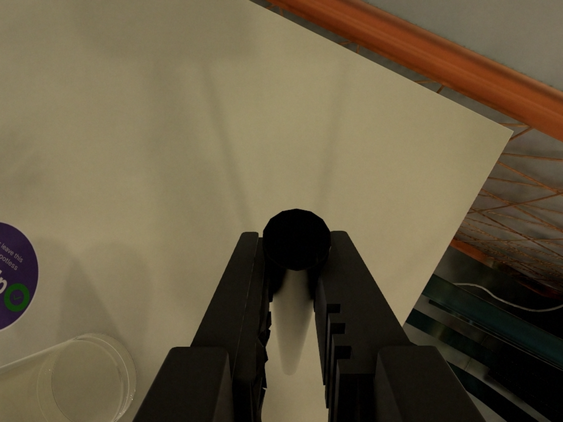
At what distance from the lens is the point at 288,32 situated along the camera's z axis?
349 mm

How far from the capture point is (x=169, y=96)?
1.161ft

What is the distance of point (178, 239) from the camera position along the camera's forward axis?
33.5 cm

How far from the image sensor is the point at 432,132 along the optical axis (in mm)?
322

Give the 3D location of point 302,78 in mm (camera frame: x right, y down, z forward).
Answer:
(22, -143, 342)

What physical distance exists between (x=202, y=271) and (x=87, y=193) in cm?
15.7

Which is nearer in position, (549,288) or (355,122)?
(355,122)

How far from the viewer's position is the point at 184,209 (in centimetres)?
33.8

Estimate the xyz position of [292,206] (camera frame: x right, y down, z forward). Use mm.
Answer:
(12, -4, 328)

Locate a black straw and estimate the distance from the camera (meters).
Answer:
(296, 307), 0.068 meters

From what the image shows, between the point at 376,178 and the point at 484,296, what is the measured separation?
2.988 ft

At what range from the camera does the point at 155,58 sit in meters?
0.36

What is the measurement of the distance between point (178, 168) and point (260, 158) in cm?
9.0

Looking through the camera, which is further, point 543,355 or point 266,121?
point 543,355

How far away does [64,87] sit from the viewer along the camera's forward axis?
0.37m

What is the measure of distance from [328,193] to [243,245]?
269 mm

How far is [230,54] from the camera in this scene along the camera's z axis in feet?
1.16

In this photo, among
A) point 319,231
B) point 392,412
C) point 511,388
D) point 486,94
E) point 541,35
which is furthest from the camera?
point 511,388
